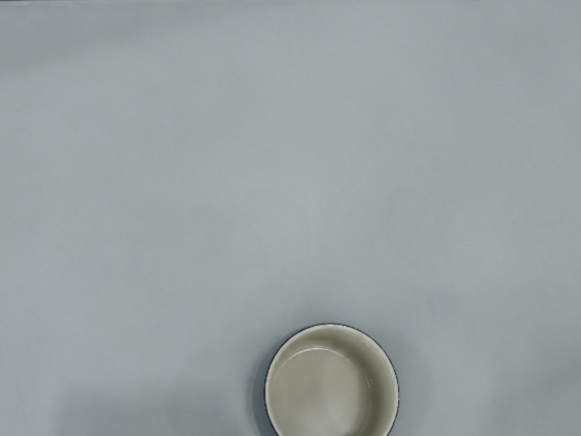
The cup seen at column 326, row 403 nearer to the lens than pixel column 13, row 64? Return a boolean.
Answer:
true
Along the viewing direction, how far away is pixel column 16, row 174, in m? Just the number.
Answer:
0.48
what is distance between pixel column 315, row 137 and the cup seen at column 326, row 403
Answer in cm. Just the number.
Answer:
21
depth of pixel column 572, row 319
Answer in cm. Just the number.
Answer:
47
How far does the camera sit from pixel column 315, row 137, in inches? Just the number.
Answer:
20
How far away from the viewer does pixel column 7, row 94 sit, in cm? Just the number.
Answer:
51
